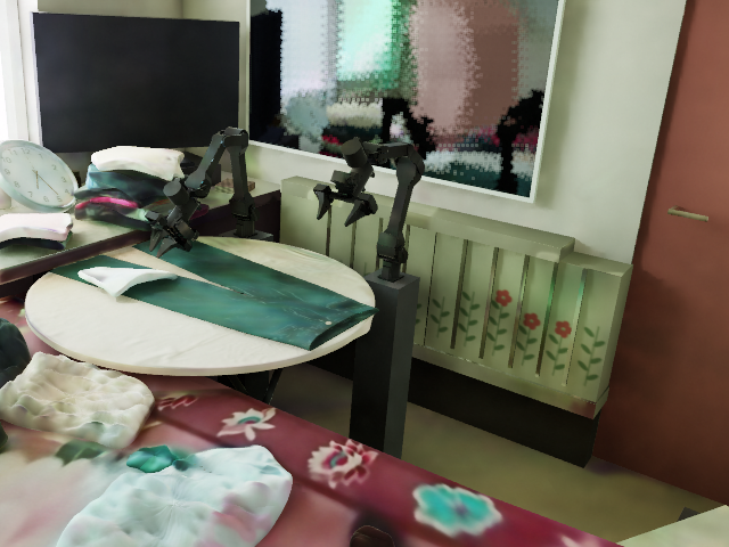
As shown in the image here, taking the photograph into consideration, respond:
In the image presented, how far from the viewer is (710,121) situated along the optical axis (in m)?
2.378

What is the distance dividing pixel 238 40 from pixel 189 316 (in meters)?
1.417

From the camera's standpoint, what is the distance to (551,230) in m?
2.722

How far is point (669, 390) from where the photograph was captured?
267.6cm

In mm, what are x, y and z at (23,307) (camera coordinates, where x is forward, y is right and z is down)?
(2197, -967, 95)

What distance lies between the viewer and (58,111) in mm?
2801

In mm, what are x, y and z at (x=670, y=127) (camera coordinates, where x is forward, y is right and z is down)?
(2445, 979, -468)

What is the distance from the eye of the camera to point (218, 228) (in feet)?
9.713

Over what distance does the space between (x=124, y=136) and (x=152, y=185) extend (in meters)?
0.554

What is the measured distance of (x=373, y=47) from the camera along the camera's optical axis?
282.4cm

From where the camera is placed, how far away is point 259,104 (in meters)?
3.165

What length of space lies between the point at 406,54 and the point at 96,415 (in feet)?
5.634

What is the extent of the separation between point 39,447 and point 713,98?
2105 millimetres

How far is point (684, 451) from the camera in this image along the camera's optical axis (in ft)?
8.879

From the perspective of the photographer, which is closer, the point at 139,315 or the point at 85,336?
the point at 85,336

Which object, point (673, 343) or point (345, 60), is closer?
point (673, 343)

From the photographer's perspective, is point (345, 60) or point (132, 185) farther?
point (345, 60)
